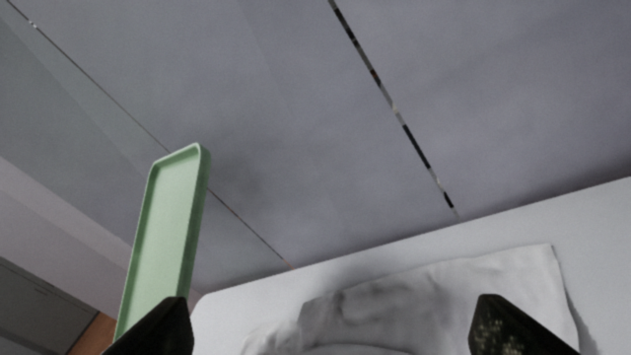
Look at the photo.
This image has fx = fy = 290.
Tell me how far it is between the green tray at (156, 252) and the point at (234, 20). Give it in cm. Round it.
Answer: 36 centimeters.
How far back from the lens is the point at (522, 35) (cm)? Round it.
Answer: 35 centimeters.
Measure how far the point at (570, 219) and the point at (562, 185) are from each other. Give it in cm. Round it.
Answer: 8 centimeters.
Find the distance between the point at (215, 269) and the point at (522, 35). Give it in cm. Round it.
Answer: 83 centimeters.
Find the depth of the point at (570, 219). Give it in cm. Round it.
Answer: 41 centimeters.
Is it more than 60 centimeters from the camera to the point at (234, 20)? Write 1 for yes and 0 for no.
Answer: 0
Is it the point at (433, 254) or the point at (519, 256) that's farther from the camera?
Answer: The point at (433, 254).
